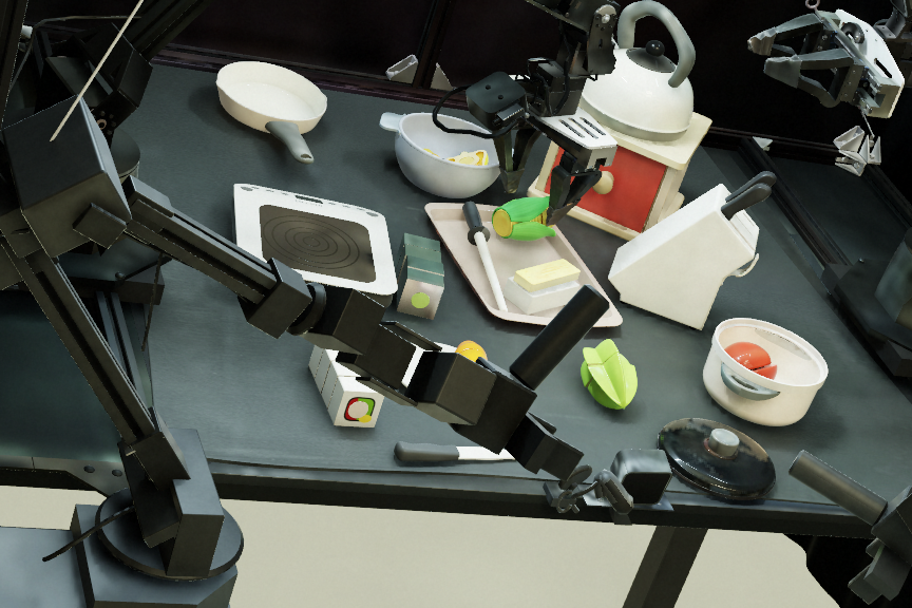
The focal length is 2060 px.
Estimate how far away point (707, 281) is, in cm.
205.4
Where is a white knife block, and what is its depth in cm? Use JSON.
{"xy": [679, 291], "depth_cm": 206.4}
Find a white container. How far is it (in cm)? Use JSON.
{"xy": [724, 374], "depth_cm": 192.8}
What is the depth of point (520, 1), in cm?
234.9
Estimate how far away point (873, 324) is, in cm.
213.5
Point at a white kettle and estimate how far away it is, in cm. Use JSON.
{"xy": [668, 110], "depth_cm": 217.1}
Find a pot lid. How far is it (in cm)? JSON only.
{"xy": [747, 467], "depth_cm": 185.5}
